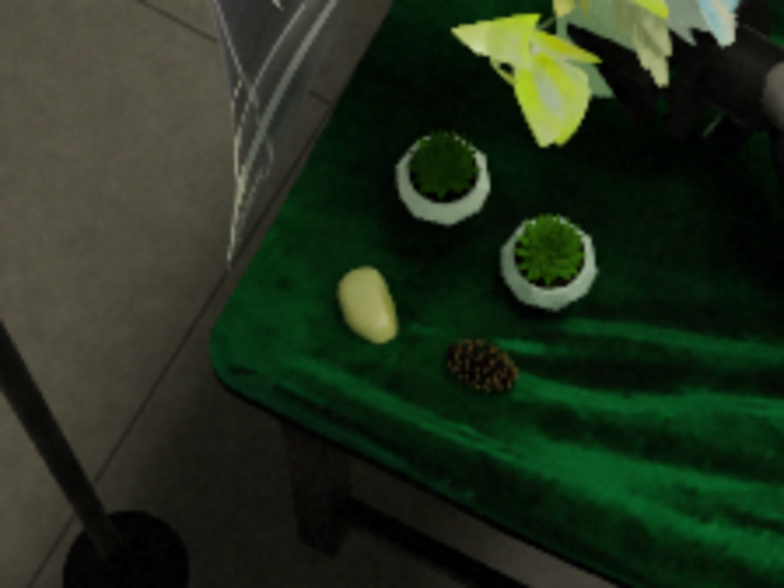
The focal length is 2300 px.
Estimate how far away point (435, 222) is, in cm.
158.7
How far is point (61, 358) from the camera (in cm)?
228.1
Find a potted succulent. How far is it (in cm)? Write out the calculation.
Location: (432, 194)
Edge pixels: (414, 143), (470, 213)
Apparent size = √((470 − 414)² + (213 − 143)²) = 90 px
Real size ≈ 6.1 cm
Depth = focal length × real size ÷ apparent size = 2300 × 6.1 ÷ 90 = 155.9 cm
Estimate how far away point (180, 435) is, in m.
2.258
